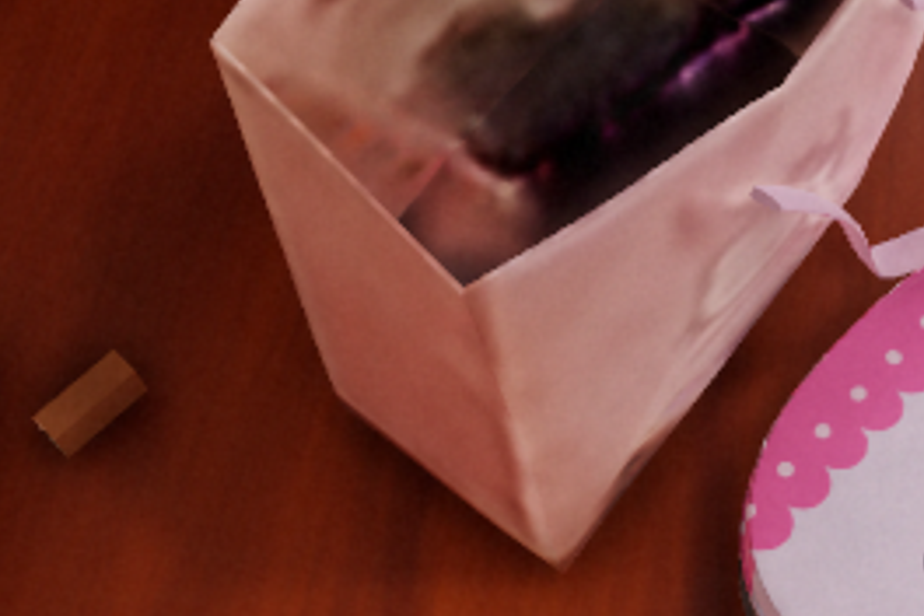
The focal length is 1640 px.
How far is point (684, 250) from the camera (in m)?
0.26
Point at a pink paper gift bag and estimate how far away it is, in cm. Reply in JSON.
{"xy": [593, 327], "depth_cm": 25.7}
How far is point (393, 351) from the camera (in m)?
0.28
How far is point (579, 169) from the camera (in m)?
0.32
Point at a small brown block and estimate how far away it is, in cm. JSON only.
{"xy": [78, 428], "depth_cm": 35.2}
